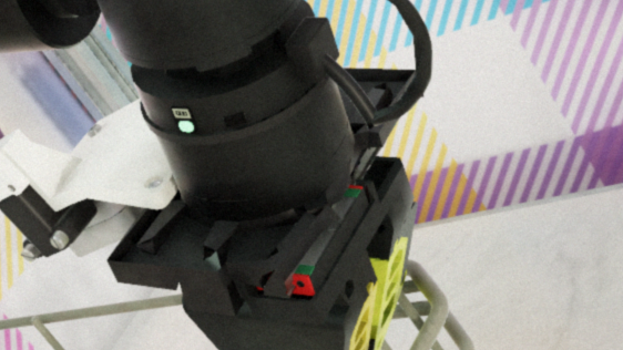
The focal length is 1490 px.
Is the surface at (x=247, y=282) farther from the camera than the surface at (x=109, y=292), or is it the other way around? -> the surface at (x=109, y=292)
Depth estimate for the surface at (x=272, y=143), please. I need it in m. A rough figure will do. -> around 0.43 metres
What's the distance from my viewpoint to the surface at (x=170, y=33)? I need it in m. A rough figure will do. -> around 0.40 metres
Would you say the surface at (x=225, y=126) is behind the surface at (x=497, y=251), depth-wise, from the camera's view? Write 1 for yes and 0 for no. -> 0
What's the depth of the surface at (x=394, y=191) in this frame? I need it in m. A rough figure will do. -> around 0.46 metres
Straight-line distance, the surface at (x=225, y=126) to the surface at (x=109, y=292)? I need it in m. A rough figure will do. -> around 0.60 metres
